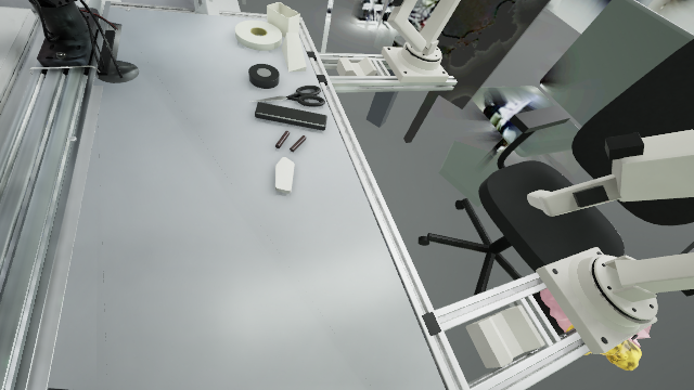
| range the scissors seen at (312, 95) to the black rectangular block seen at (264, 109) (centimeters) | 12.3 |
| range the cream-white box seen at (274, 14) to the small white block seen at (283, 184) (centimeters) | 51.8 |
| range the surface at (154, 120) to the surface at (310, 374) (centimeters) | 49.0 |
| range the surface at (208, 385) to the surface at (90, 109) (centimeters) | 49.2 |
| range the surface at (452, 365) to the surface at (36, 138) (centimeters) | 70.5 |
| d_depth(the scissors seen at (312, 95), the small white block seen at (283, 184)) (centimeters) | 14.9 |
